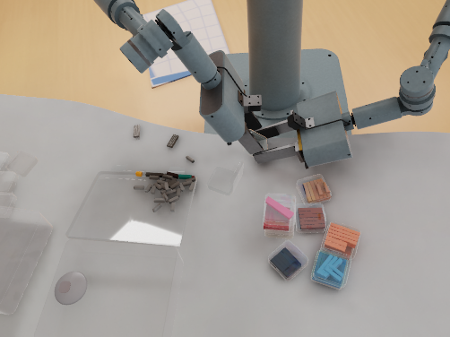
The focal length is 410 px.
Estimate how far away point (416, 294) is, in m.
0.664
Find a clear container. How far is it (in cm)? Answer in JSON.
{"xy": [219, 185], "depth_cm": 83.9}
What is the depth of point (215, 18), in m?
2.367
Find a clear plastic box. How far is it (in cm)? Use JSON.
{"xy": [129, 254], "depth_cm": 77.2}
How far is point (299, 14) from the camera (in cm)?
116.9
